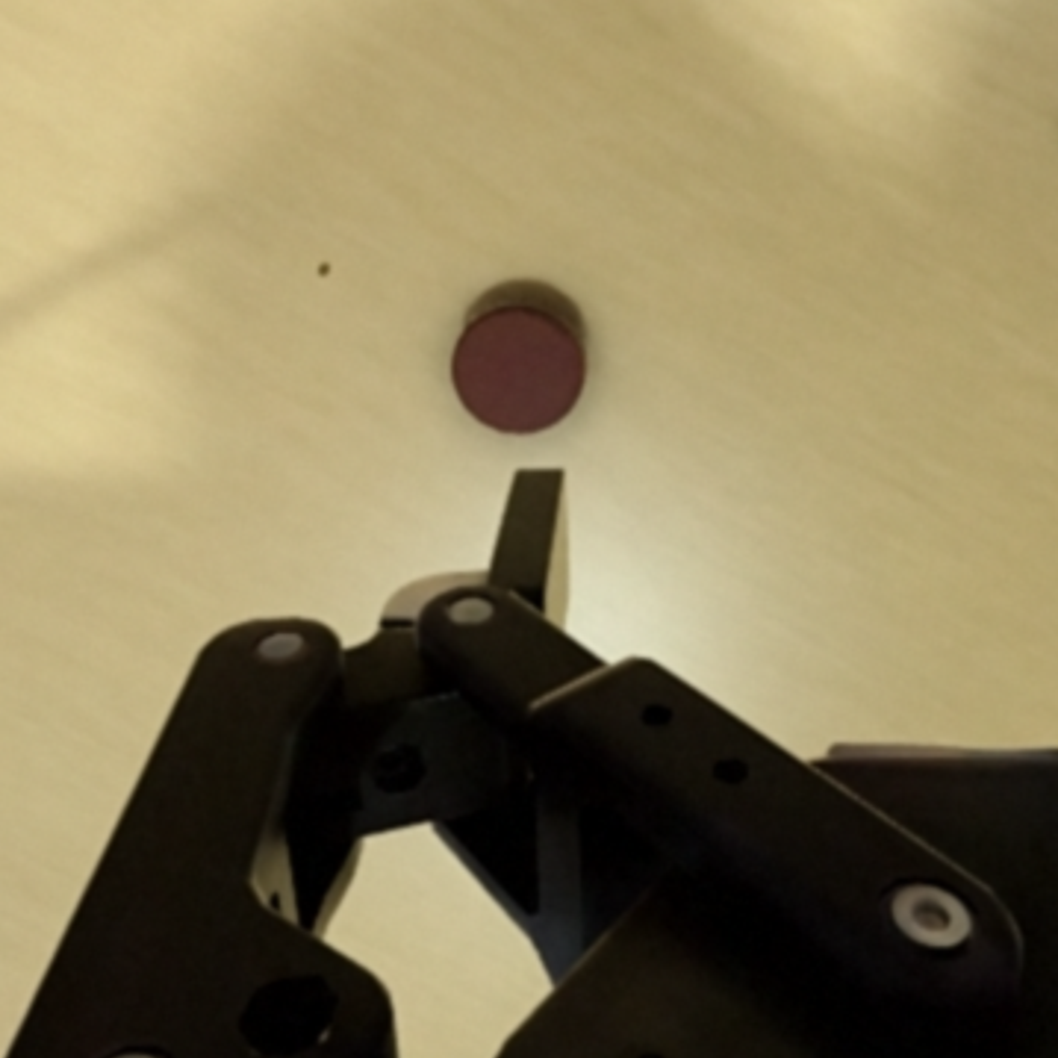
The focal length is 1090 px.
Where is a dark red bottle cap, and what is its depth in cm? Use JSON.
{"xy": [517, 363], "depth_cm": 32.4}
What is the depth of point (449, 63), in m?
0.312
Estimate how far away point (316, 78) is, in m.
0.315
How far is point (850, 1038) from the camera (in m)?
0.070
